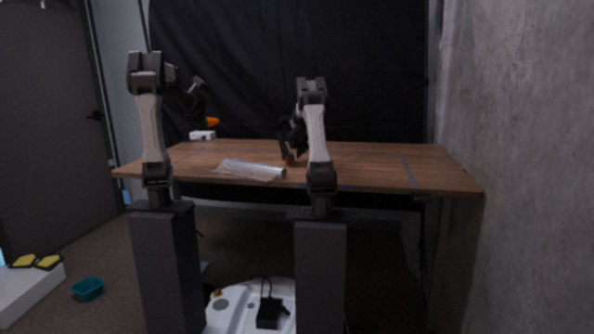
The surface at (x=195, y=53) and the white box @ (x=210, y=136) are 0.49 m apart.
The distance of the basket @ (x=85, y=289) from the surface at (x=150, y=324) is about 1.34 m.
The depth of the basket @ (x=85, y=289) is 2.08 m.
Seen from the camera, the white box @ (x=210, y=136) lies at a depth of 1.97 m.
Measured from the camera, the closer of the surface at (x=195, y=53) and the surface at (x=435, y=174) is the surface at (x=435, y=174).
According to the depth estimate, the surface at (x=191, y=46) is 1.92 m from the camera.
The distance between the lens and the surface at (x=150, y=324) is 1.08 m.
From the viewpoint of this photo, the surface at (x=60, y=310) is 1.92 m away.
